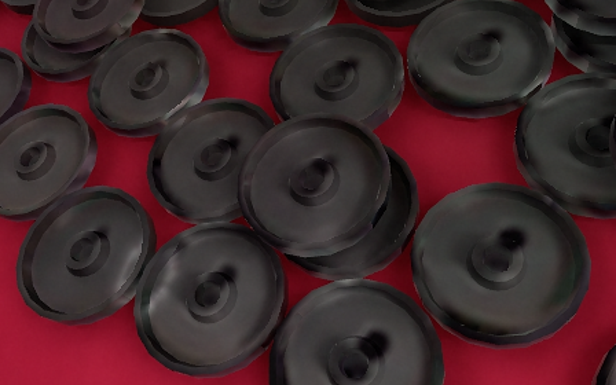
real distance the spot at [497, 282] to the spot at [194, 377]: 6.5 cm.
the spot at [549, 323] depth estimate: 10.8 cm.
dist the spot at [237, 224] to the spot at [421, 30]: 6.7 cm.
